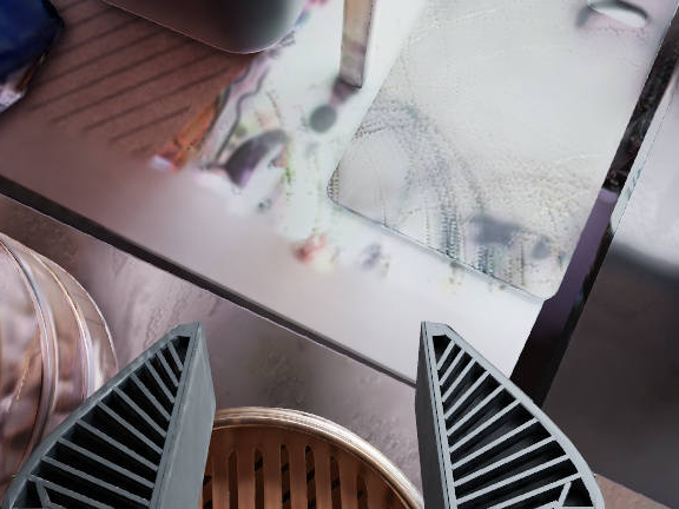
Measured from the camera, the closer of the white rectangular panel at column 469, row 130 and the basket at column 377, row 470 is the basket.
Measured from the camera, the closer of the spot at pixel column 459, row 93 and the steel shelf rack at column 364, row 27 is the steel shelf rack at column 364, row 27.
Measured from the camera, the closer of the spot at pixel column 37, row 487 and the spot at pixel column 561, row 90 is the spot at pixel column 37, row 487.
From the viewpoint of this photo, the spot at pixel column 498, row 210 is 25.1 inches away.
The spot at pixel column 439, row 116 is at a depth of 25.9 inches.
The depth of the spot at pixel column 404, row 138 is 25.6 inches.
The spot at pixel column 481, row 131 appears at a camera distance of 25.8 inches.
